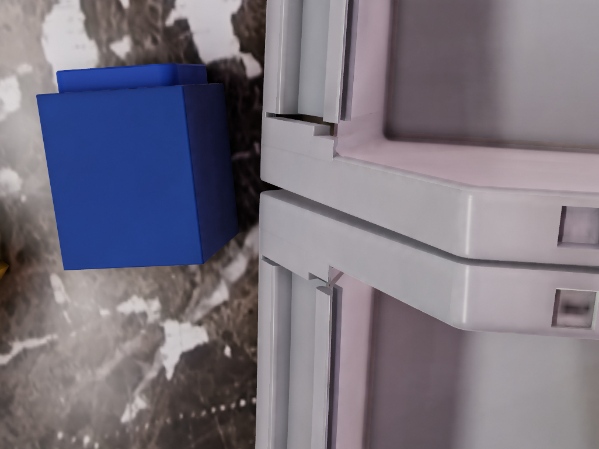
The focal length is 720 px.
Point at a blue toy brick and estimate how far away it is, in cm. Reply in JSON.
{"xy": [167, 161], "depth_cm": 15.2}
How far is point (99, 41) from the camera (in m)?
0.179
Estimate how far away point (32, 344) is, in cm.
19.8
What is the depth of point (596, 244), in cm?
10.3
